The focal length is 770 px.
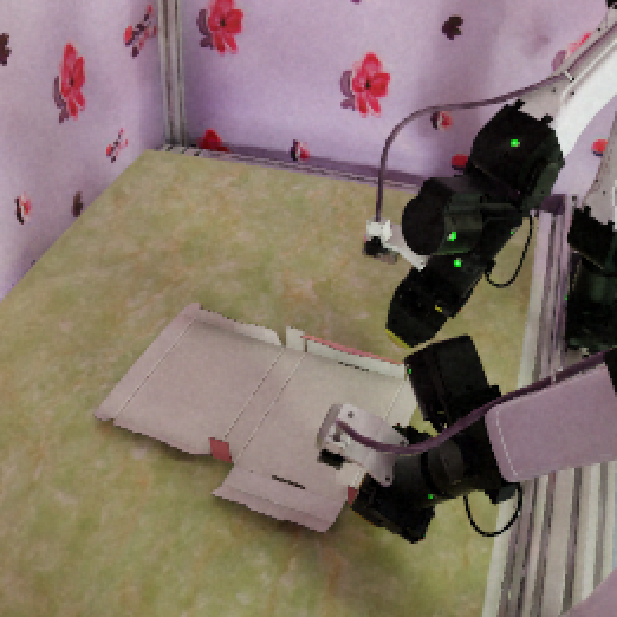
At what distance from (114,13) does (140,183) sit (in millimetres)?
288

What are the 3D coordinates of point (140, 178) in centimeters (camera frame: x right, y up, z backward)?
(-28.8, 22.0, -128.3)

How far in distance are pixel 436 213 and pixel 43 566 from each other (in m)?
0.518

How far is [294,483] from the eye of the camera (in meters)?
0.805

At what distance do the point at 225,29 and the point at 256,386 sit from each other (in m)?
0.695

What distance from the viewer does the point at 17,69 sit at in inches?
37.41

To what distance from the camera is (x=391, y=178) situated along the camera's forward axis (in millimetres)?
1373

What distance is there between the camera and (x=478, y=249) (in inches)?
29.74

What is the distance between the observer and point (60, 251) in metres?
1.122

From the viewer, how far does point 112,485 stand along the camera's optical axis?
2.620 feet

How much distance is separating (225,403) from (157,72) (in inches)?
28.20

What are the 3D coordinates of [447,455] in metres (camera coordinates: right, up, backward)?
(0.102, -0.109, -0.556)

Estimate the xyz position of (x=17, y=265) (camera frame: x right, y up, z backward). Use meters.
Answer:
(-0.420, 0.062, -1.057)

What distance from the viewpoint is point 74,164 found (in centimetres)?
114.6

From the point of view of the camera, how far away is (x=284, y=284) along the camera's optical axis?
106.4 centimetres

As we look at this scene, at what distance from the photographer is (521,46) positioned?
3.761 feet
